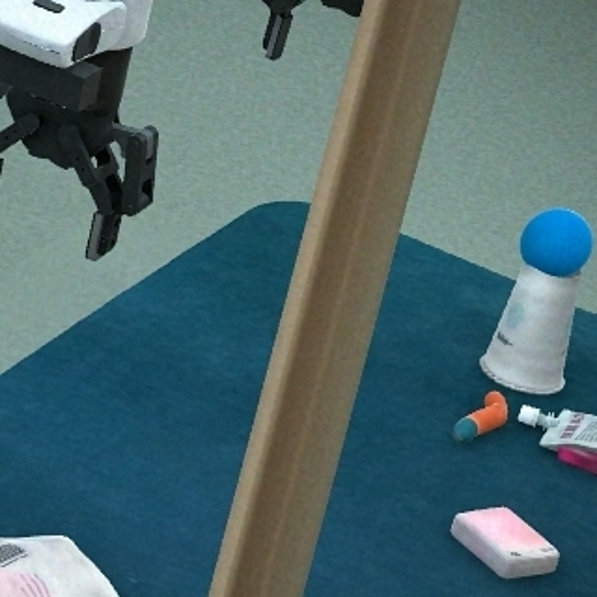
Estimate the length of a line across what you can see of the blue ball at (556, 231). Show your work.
Real size ≈ 5.8 cm
Opposite edges: (556, 208), (556, 275)
Apparent size = 275 − 208 = 67 px
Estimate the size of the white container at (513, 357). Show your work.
Real size ≈ 11.0 cm
Opposite edges: (519, 391), (537, 270)
Apparent size = √((537 − 519)² + (391 − 270)²) = 122 px
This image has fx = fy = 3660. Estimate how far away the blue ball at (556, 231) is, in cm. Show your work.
Distance from the camera = focal length × real size / apparent size = 3660 × 5.8 / 67 = 316.8 cm
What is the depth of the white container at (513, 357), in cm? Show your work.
Distance from the camera = focal length × real size / apparent size = 3660 × 11.0 / 122 = 330.0 cm
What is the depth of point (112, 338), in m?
3.112
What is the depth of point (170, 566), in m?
2.775
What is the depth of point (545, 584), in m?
2.880
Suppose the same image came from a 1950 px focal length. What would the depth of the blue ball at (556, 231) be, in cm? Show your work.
Distance from the camera = focal length × real size / apparent size = 1950 × 5.8 / 67 = 168.8 cm
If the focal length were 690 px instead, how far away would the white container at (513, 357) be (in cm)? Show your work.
Distance from the camera = focal length × real size / apparent size = 690 × 11.0 / 122 = 62.2 cm
